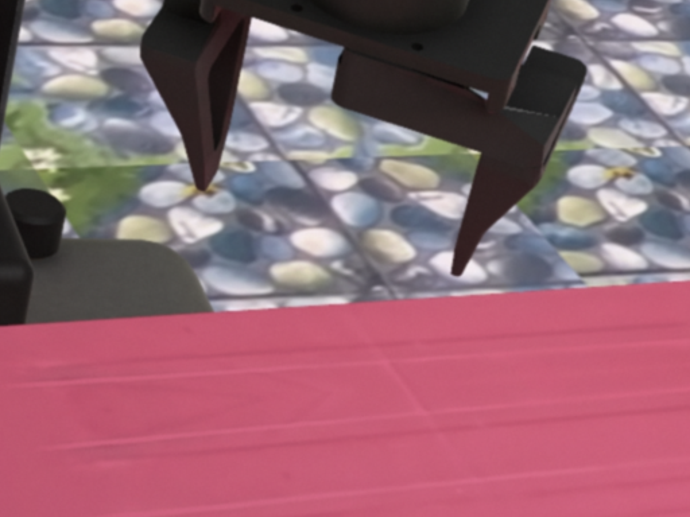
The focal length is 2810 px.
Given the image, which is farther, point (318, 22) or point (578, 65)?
point (578, 65)

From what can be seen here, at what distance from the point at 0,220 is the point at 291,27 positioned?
0.70m

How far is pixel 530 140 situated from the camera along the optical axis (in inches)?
34.59

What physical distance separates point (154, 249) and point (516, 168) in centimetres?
86.8

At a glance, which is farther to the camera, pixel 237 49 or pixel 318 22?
pixel 237 49

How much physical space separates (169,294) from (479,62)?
83.6 centimetres

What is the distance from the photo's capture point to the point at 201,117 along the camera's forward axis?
92.6cm

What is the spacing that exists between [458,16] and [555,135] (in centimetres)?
4.9

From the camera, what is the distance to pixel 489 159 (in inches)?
34.84

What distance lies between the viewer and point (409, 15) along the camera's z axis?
874 millimetres

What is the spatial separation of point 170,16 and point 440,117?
98 mm

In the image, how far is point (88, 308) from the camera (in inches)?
65.33

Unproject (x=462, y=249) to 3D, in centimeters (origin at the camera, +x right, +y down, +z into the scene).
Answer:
(3.9, -0.3, 93.5)

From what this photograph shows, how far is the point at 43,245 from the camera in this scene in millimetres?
1686

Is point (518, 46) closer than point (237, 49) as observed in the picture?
Yes

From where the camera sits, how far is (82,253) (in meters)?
1.71

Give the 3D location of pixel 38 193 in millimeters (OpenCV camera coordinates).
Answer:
(-185, -39, 1702)

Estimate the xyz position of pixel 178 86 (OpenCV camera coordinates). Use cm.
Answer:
(-5.4, -5.6, 91.1)

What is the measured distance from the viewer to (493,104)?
87.5cm

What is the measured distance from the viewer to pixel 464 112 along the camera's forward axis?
0.88m
